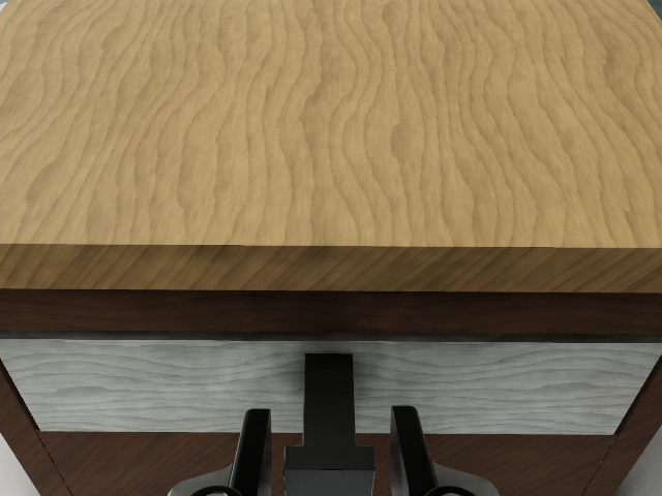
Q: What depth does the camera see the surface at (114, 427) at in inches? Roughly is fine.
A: 8 inches
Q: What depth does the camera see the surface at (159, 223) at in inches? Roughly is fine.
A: 6 inches
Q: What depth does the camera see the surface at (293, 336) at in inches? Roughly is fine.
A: 7 inches
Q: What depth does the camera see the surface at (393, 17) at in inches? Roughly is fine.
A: 8 inches
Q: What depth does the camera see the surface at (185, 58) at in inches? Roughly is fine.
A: 7 inches
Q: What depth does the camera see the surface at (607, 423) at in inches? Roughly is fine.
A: 8 inches
